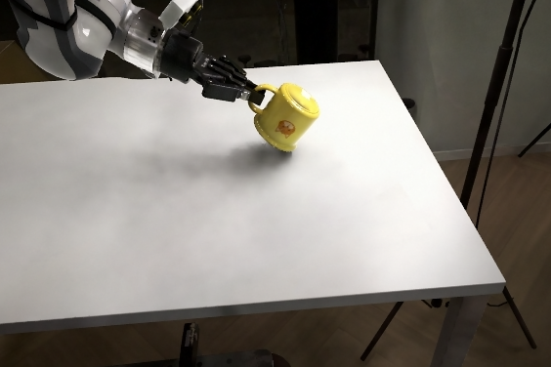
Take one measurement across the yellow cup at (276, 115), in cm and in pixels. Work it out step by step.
Real size ≈ 11.4 cm
Opposite edges: (261, 136), (298, 86)
Size in the image = √((298 - 261)² + (136 - 86)²) = 62 px
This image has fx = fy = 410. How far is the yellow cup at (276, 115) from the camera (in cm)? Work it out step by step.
Distance from the camera = focal length × real size / size in the image = 410 × 11.4 / 62 = 75.4 cm
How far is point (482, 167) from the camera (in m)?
1.964
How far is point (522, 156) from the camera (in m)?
2.017
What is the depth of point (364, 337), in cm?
129.8
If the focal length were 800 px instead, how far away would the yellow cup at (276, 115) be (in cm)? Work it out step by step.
Distance from the camera = focal length × real size / size in the image = 800 × 11.4 / 62 = 147.1 cm
